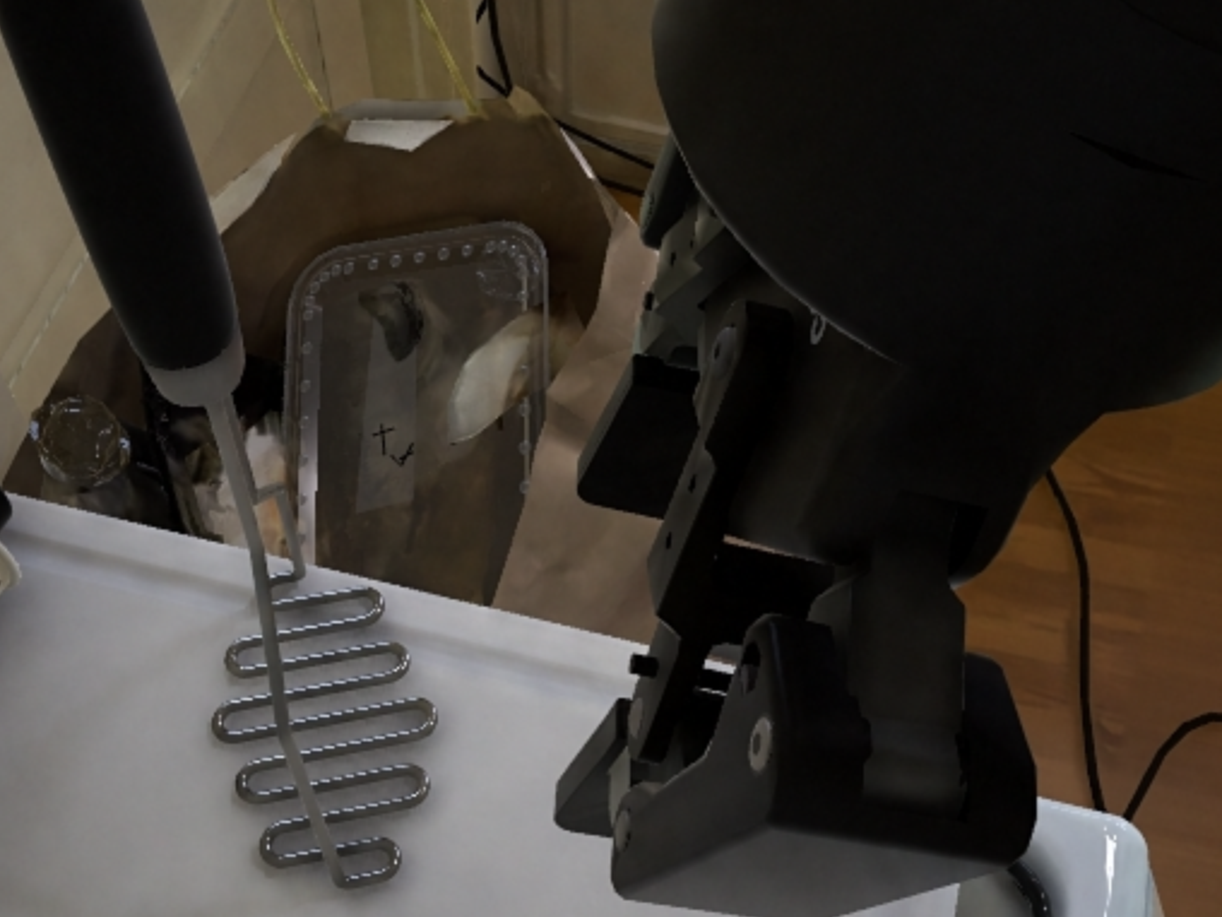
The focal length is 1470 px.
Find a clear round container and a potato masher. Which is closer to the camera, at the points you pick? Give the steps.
Clear round container: pixel (75, 432), depth ~ 68.9 cm
Potato masher: pixel (87, 42), depth ~ 23.4 cm
Compare the depths: 23.4 < 68.9
Closer: potato masher
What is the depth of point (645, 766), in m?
0.214
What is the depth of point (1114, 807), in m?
1.483
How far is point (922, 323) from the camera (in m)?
0.132
